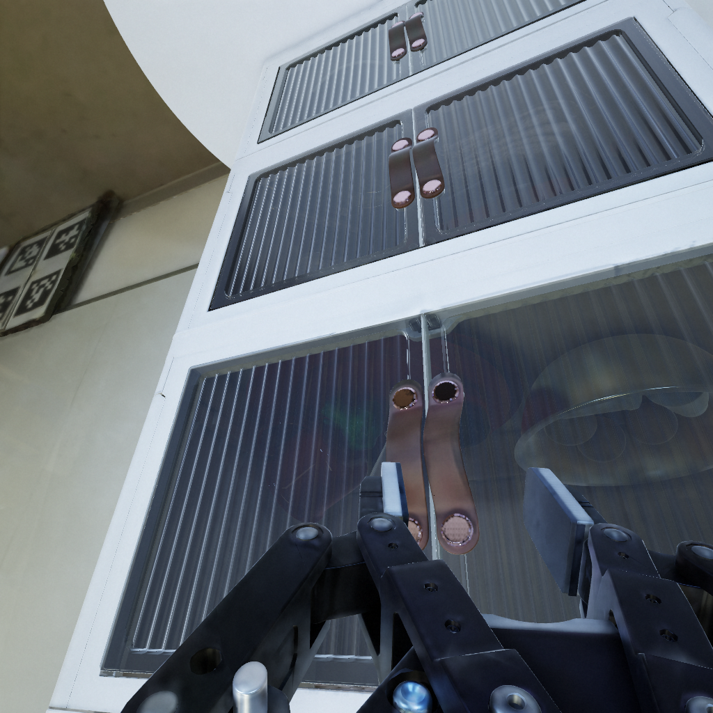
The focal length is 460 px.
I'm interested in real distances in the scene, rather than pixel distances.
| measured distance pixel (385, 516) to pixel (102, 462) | 42.4 in. |
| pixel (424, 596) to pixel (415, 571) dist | 0.3 in. |
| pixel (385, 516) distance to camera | 4.6 in. |
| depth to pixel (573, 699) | 2.8 in. |
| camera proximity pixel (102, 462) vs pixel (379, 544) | Pixel (379, 544). |
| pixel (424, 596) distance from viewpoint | 3.3 in. |
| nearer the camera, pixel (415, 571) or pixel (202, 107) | Pixel (415, 571). |
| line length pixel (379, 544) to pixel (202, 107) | 33.8 in. |
